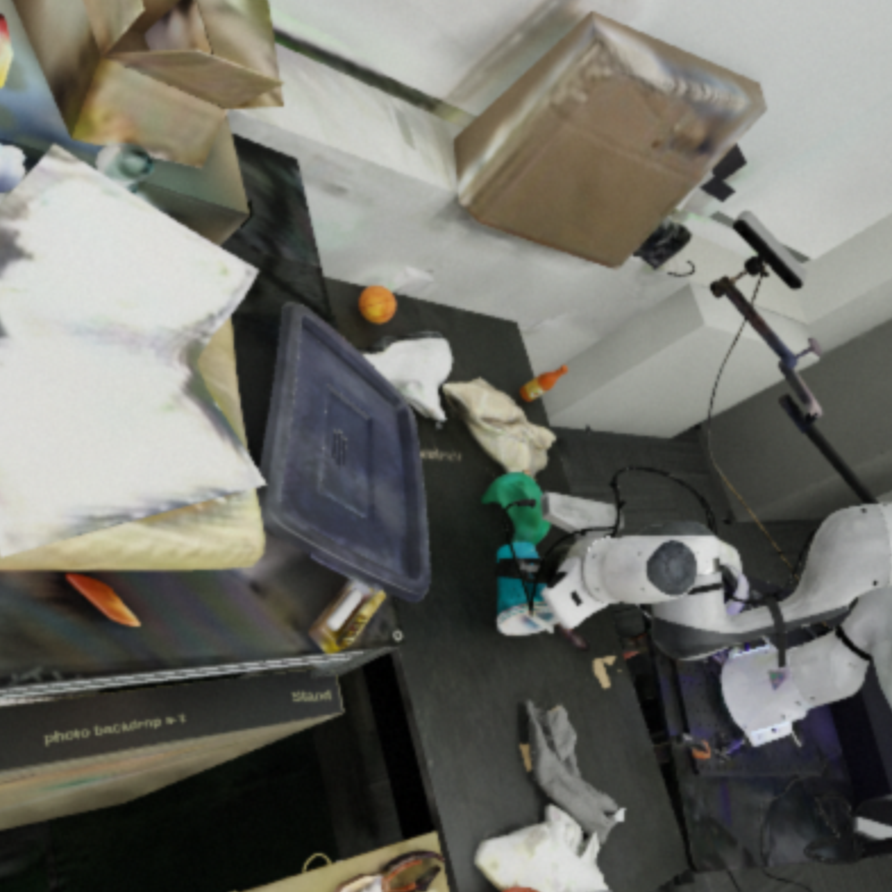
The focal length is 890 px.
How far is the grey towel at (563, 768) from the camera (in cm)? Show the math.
Actual size ≈ 23.6 cm
Edge pixels: (525, 703), (605, 839)
Size in the image = √((605 - 525)² + (839 - 703)²) = 158 px
Distance from the camera = focal length · actual size / size in the image = 890 · 23.6 / 158 = 132.9 cm
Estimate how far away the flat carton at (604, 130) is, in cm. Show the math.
Actual size ≈ 49.8 cm
Edge pixels: (509, 233), (680, 49)
Size in the image = √((680 - 509)² + (233 - 49)²) = 251 px
Distance from the camera = focal length · actual size / size in the image = 890 · 49.8 / 251 = 176.6 cm
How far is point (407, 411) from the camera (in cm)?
132.0
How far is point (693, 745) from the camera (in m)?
1.554
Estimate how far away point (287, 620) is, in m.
1.023
